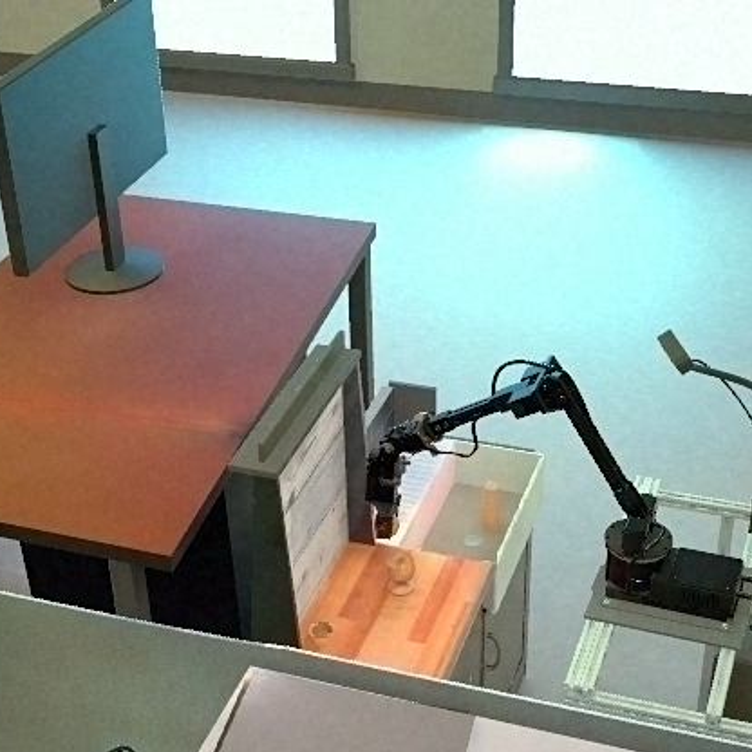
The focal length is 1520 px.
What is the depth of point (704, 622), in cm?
221.3
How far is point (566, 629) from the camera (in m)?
3.148
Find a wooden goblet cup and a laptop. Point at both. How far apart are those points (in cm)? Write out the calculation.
Wooden goblet cup: pixel (398, 577), depth ≈ 238.9 cm
Laptop: pixel (272, 720), depth ≈ 194.0 cm
Offset across the image ≈ 24.4 cm
Depth offset = 238.9 − 194.0 = 44.9 cm
Total distance = √(offset across the image² + depth offset²) = √(24.4² + 44.9²) = 51.1 cm
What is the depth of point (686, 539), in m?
3.380
